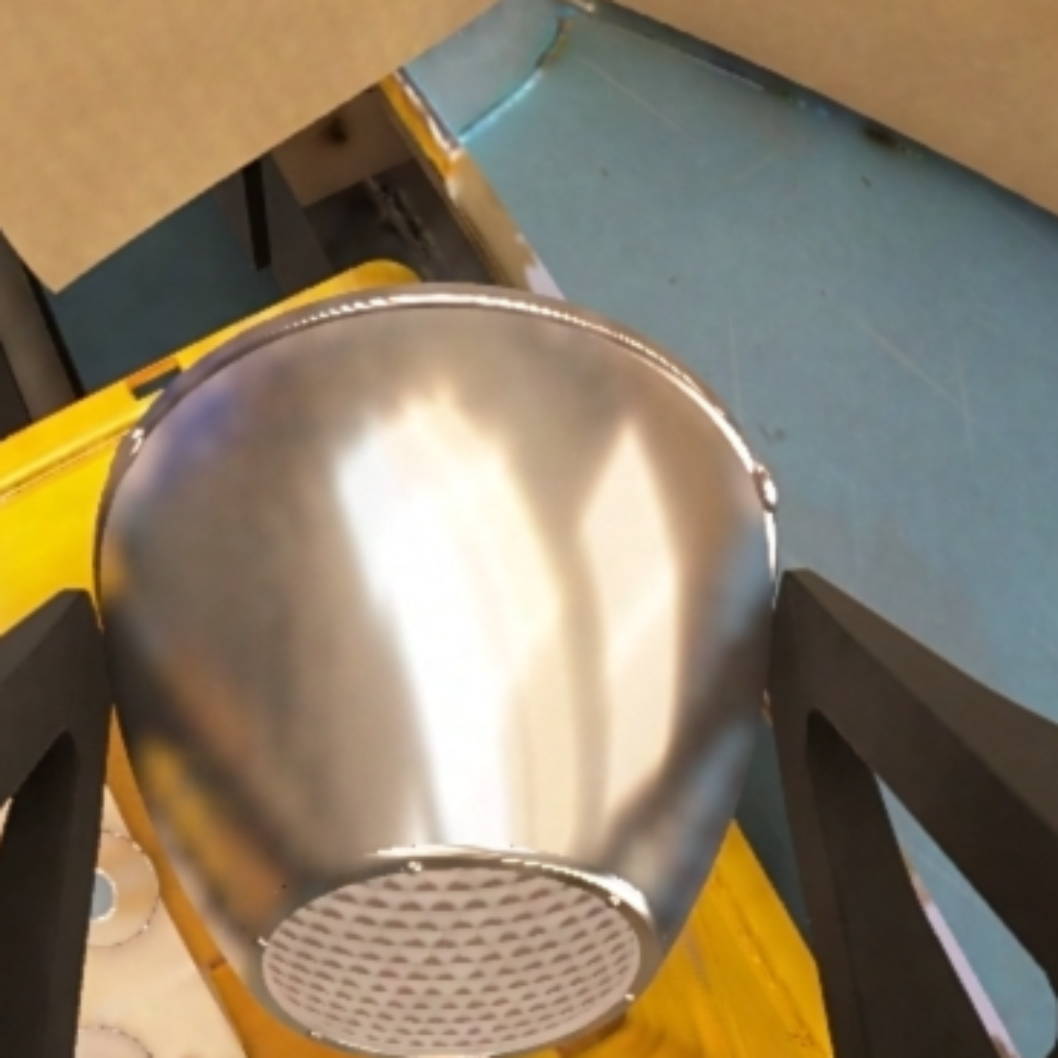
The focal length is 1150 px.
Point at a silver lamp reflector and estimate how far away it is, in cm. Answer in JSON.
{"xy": [402, 696], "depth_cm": 7.6}
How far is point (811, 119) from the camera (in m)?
0.360
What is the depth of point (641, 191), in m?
0.343
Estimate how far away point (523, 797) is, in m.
0.074
